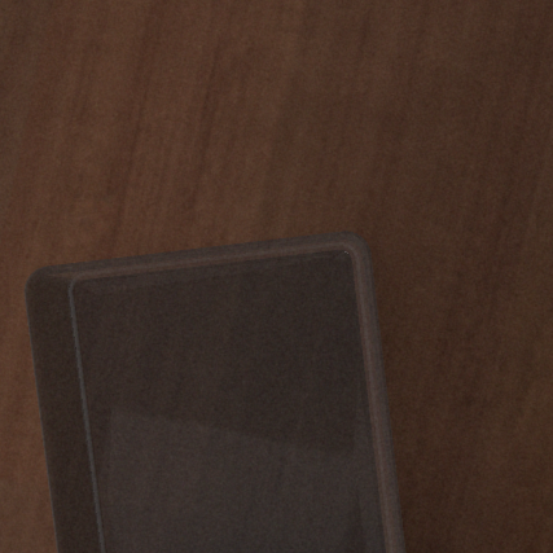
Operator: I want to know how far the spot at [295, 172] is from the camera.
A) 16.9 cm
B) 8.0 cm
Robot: A
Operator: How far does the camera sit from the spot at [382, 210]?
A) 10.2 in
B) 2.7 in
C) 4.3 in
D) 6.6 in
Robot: D
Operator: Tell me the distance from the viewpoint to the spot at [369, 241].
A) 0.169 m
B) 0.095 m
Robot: A
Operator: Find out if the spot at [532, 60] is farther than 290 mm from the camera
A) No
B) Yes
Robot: A
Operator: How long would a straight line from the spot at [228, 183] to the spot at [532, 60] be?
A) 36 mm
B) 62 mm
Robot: B
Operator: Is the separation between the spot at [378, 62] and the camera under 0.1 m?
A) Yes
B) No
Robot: B
